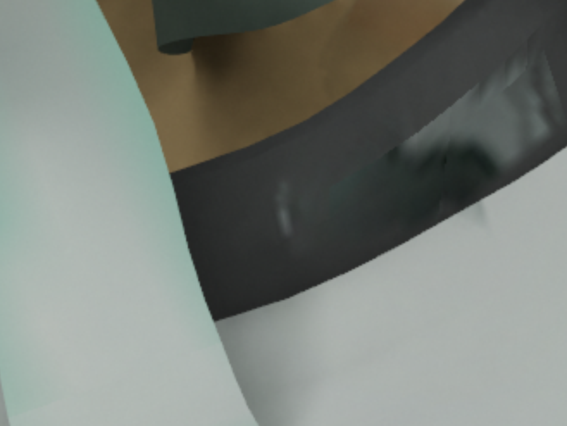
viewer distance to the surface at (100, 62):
412 mm
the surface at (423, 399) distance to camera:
424 mm
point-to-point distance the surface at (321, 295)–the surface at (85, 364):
41 mm
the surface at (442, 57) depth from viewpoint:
445 mm
